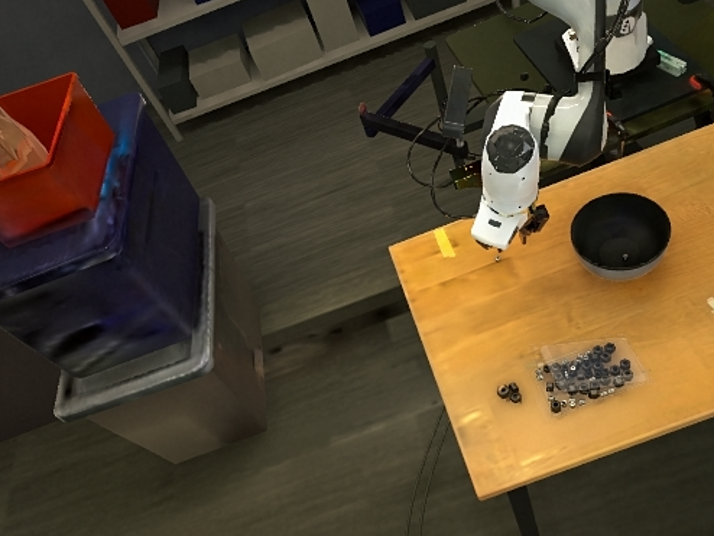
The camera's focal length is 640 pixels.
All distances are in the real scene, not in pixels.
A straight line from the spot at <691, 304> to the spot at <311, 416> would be 1.3 m long.
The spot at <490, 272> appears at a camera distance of 1.3 m.
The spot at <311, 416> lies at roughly 2.1 m from the camera.
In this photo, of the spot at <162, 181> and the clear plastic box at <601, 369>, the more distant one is the spot at <162, 181>.
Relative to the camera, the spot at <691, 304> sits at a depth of 1.1 m.
